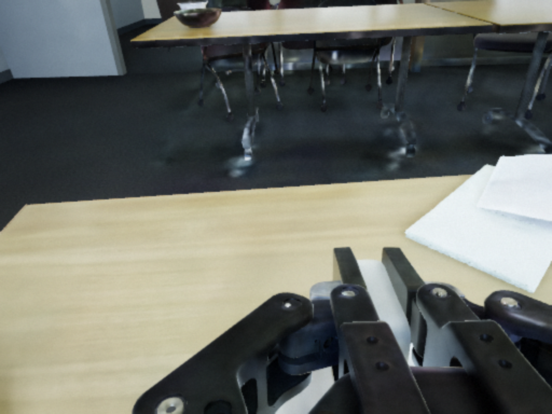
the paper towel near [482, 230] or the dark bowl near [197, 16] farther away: The dark bowl.
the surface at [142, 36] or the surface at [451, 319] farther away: The surface at [142, 36].
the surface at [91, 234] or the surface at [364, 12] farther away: The surface at [364, 12].
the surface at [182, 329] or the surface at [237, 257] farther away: The surface at [237, 257].
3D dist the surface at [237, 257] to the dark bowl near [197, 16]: 1484 millimeters.
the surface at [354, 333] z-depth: 95 millimeters.
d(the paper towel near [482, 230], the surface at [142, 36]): 1513 millimeters.
